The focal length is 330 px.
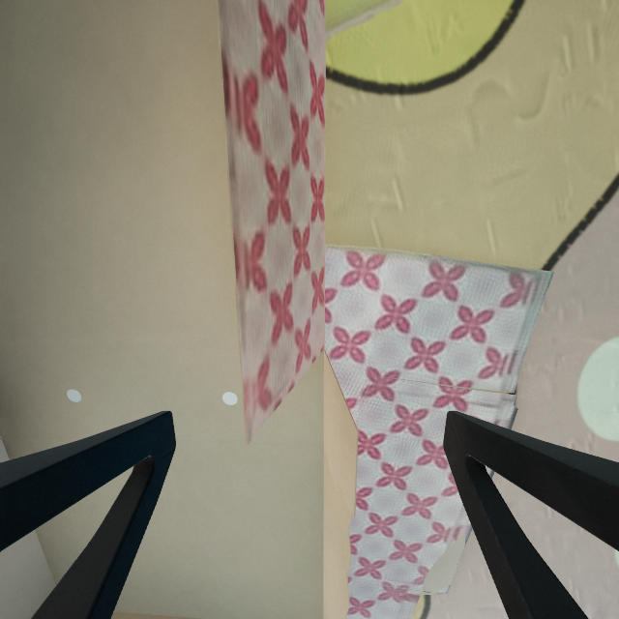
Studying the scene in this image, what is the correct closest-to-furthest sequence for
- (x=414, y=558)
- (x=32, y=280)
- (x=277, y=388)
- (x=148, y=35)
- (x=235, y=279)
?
(x=235, y=279)
(x=277, y=388)
(x=148, y=35)
(x=32, y=280)
(x=414, y=558)

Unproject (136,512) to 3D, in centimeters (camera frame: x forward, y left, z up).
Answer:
(8.6, 4.5, -5.3)

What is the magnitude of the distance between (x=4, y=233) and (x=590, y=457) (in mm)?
230

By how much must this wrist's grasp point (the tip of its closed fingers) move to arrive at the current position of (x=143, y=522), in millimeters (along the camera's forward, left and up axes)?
(-20, 45, -19)

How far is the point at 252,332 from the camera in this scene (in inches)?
3.69

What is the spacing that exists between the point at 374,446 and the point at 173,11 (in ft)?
0.727

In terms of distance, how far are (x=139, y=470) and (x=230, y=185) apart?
0.272ft

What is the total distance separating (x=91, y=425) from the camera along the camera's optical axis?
0.616 feet

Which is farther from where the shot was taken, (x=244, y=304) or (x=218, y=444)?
(x=218, y=444)

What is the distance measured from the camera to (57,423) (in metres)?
0.188

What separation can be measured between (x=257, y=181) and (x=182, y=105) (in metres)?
0.082

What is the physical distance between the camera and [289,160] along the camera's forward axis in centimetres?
10.8

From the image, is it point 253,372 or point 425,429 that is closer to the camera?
point 253,372

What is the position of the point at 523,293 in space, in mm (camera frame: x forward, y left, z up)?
(155, -101, 8)

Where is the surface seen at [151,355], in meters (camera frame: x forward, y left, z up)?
(0.172, 0.083, -0.024)

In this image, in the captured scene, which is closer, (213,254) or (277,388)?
(277,388)

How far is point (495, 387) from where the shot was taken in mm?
169

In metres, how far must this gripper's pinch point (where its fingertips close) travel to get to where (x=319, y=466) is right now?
0.093

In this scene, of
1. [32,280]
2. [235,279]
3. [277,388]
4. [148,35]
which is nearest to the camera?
[235,279]

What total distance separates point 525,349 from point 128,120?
0.213m

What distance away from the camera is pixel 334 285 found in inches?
6.20

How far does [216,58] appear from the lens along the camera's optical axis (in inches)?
5.30

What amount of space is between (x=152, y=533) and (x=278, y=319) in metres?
0.197

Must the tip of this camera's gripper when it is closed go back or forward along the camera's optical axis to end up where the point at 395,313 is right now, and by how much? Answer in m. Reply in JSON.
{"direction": "forward", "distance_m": 0.051}

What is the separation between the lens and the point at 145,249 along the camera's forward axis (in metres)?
0.157

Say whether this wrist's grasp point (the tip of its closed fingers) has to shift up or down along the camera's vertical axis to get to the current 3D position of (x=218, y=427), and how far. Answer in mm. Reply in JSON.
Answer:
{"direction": "down", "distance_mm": 27}

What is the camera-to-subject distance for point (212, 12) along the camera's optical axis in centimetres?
13.0
